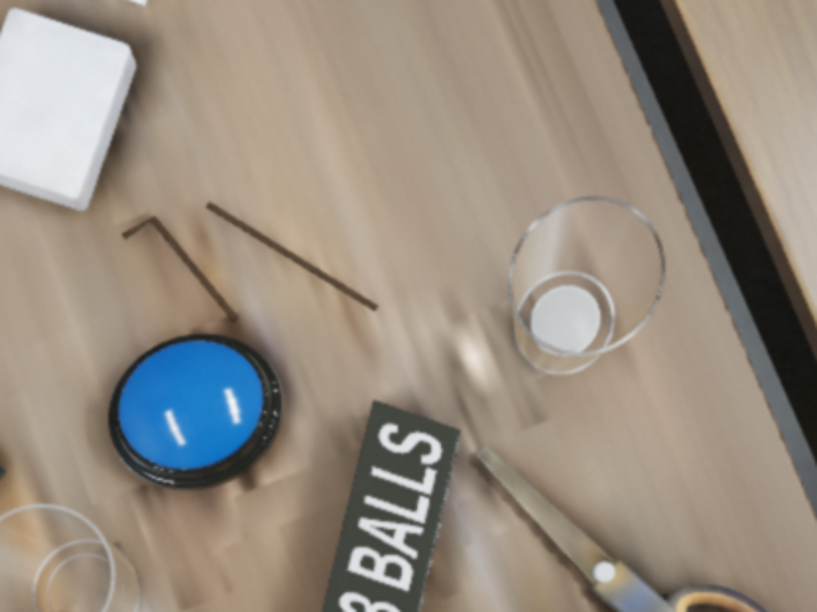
What distance is the clear tumbler at 42,601 from the camera at, in millimetres? Digits only.
=> 833
open gripper how much for the blue button at 217,408, in millimetres? Digits only.
=> 94
What's the range from the camera to the blue button at 217,408, in millimetres? Digits only.
=> 820
